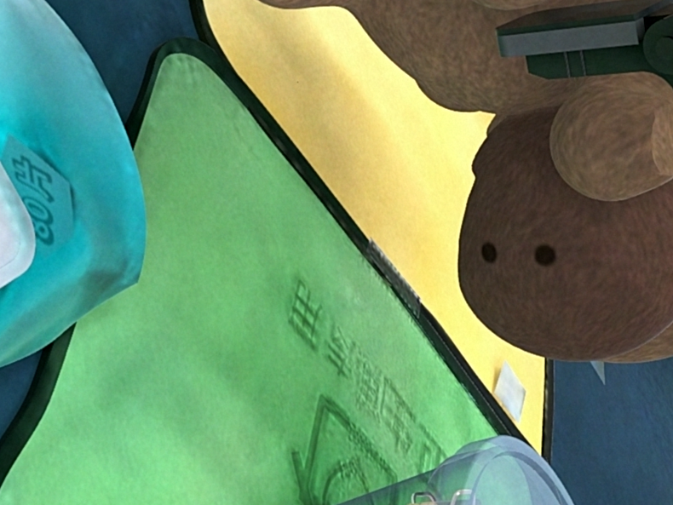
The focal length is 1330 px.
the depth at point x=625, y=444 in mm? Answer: 735
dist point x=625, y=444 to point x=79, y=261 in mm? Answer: 485
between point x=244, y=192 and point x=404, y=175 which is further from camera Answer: point x=404, y=175
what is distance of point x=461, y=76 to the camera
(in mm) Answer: 363
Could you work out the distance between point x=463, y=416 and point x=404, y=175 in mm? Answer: 105
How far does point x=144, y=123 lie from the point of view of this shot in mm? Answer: 407
